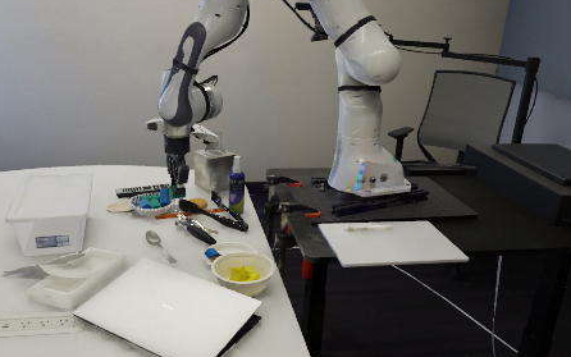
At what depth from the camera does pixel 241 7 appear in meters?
1.207

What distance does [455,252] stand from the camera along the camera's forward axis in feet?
3.812

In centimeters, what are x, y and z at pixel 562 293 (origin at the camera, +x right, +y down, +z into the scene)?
(87.6, 36.5, 163.3)

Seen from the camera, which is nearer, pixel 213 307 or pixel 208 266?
pixel 213 307

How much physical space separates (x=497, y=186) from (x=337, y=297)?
1.223m

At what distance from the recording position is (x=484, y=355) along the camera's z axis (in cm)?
223.4

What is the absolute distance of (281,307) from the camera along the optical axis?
1192 mm

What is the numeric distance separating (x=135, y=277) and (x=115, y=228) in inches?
14.94

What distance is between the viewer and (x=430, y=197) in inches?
57.49

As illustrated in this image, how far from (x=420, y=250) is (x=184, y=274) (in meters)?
0.546

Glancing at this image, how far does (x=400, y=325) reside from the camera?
240.2cm

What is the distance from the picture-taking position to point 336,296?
2.609 metres

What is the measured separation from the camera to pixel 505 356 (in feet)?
7.326

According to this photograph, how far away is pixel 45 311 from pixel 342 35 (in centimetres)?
91.7

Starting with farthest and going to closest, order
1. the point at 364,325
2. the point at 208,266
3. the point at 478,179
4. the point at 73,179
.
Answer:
the point at 364,325 → the point at 478,179 → the point at 73,179 → the point at 208,266

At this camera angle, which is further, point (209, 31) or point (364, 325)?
point (364, 325)

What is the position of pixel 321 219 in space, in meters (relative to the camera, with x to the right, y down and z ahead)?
(0.091, 0.102, 1.281)
